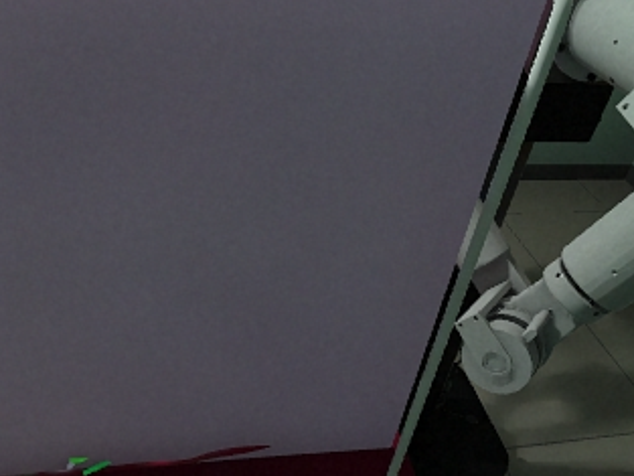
The distance from the camera to the spot at pixel x=606, y=375 is 204 centimeters.
The spot at pixel x=535, y=379 sits 198 centimeters from the camera.
The spot at pixel x=584, y=306 appears at a camera distance of 68 centimeters.
